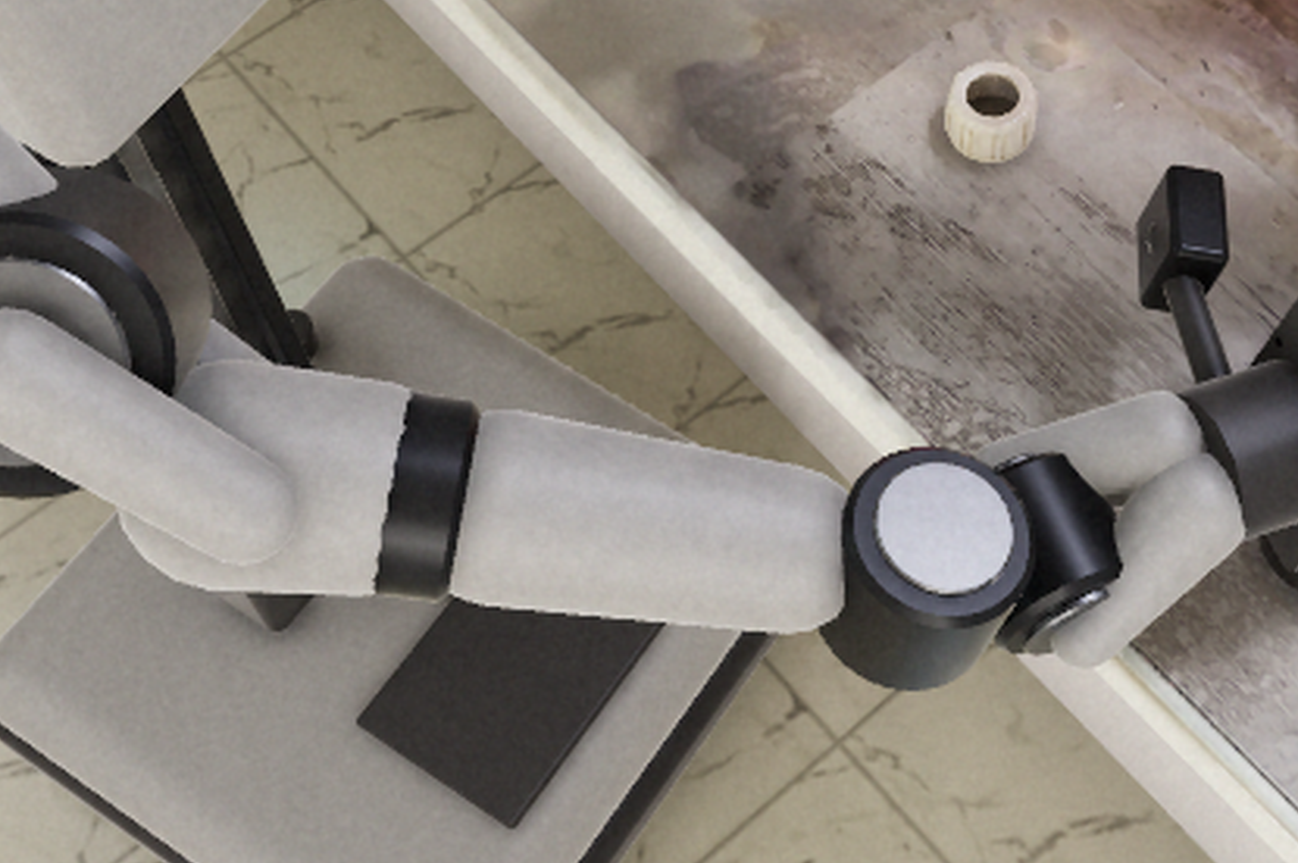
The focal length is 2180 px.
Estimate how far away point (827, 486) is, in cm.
70.0
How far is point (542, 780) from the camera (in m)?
1.599
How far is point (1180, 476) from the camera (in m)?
0.735
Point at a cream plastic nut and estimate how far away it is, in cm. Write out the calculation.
Location: (1005, 142)
Edges: (982, 162), (999, 62)
Apparent size = √((999 - 982)² + (162 - 62)²) = 101 px
Actual size ≈ 4.3 cm
Depth = focal length × actual size / apparent size = 2180 × 4.3 / 101 = 92.8 cm
